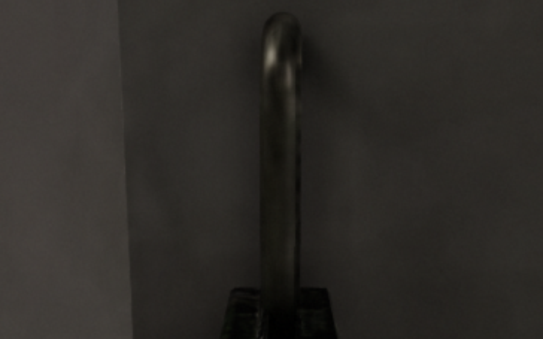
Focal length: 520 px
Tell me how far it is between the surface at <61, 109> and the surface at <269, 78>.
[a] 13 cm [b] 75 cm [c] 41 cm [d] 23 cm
d
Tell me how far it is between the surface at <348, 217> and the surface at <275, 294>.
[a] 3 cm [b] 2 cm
a
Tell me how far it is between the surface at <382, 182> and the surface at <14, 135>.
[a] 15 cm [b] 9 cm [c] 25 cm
c
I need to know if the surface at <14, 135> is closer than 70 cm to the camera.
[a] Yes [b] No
a
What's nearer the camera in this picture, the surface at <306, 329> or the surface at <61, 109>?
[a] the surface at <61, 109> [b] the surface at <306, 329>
b
